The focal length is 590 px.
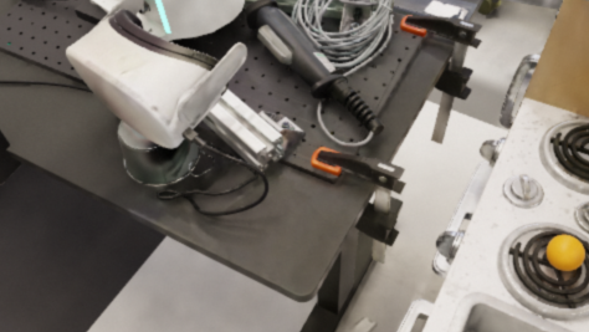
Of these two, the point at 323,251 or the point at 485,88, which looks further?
the point at 485,88

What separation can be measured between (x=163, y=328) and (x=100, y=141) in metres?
0.698

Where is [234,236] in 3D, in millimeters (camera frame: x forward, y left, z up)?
(646, 67, -79)

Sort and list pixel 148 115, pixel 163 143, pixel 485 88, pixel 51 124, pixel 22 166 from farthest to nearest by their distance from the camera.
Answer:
pixel 485 88 → pixel 22 166 → pixel 51 124 → pixel 163 143 → pixel 148 115

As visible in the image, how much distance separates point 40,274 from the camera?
1395mm

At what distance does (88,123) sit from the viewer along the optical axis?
75.7cm

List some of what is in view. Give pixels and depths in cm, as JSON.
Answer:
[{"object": "curved silver handle", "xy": [512, 92], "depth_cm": 100.7}]

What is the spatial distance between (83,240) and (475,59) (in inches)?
48.87

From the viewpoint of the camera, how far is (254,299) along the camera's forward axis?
4.424ft

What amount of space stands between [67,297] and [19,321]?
119 millimetres

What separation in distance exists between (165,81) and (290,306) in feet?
2.853

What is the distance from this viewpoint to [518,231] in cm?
78.8

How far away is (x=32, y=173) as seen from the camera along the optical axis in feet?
5.196

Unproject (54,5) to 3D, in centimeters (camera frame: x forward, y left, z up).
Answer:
(89.4, 37.6, 25.1)

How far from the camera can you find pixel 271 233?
2.125 ft

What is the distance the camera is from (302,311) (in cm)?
132.9

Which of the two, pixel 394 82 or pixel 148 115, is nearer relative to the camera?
pixel 148 115

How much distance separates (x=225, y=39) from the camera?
828 millimetres
